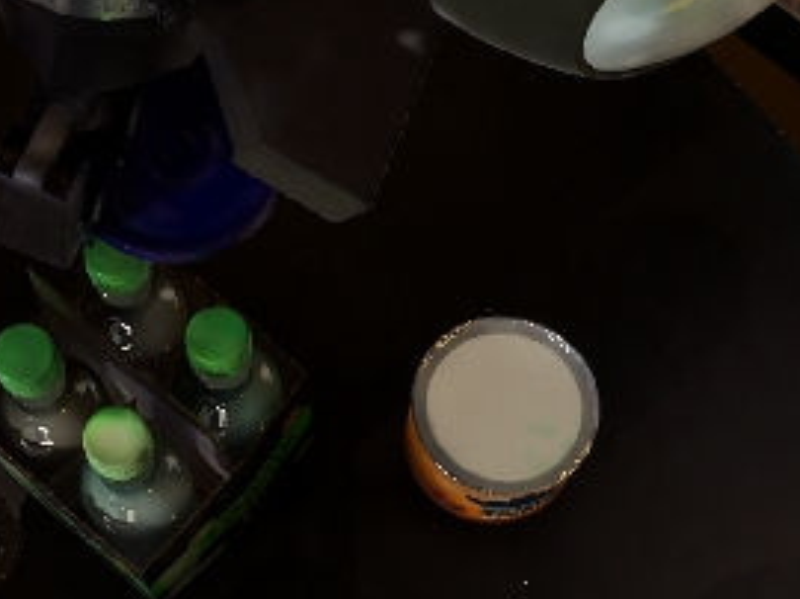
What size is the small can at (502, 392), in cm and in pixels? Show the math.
Actual span: about 10.0 cm
Edges: (502, 318), (502, 524)
Span in the image = 524 - 318 = 206 px
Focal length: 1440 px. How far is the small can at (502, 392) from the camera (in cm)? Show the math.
Distance = focal length * actual span / span in the image = 1440 * 10.0 / 206 = 69.9 cm
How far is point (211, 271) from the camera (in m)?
0.753
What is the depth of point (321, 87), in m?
0.386
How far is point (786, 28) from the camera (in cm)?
80.1
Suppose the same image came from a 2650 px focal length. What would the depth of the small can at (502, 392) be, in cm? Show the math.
Distance = focal length * actual span / span in the image = 2650 * 10.0 / 206 = 128.6 cm
